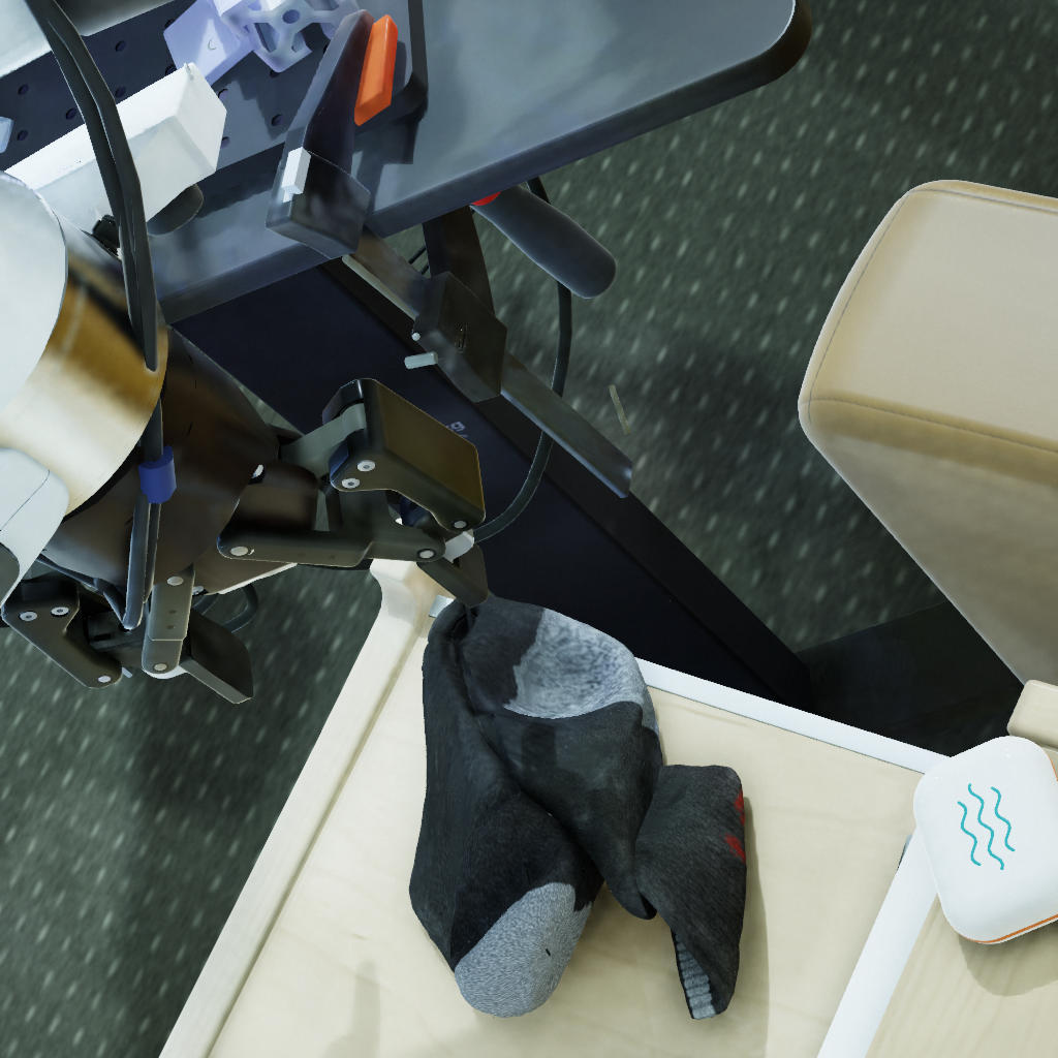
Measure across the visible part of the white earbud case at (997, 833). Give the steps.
Physical span ≈ 5.8 cm
Endpoints: (971, 748), (1027, 931)
Apparent span = √((1027 - 971)² + (931 - 748)²) = 191 px
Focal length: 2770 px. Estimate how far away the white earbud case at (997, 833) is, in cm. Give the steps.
Distance from the camera = focal length · physical span / apparent span = 2770 · 5.8 / 191 = 84.1 cm
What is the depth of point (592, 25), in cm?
106.5
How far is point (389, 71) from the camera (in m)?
1.07
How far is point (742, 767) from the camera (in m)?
0.93
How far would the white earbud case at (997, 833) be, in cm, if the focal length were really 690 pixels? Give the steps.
Distance from the camera = focal length · physical span / apparent span = 690 · 5.8 / 191 = 21.0 cm
